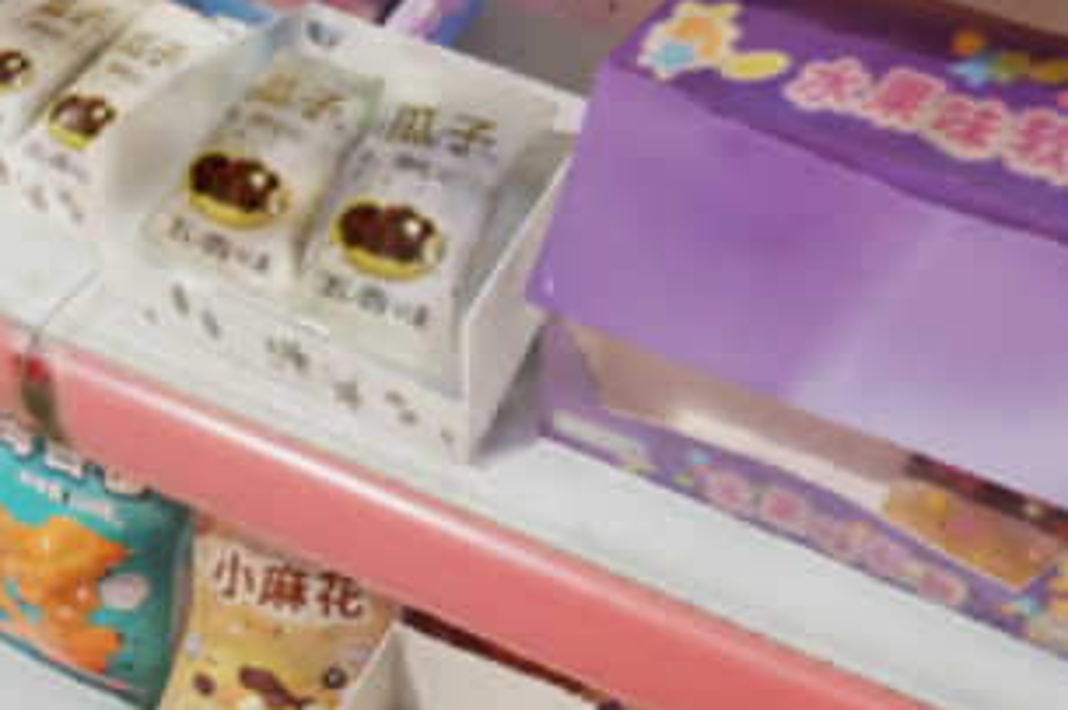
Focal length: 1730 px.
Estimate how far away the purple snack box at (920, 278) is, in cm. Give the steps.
True span ≈ 16.9 cm
Edge pixels: (828, 559), (1006, 18)
Span in pixels = √((1006 − 828)² + (559 − 18)²) = 570 px
Distance from the camera = focal length × true span ÷ span in pixels = 1730 × 16.9 ÷ 570 = 51.3 cm
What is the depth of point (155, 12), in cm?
68.9
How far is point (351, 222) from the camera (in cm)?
59.3
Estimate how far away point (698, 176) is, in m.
0.513
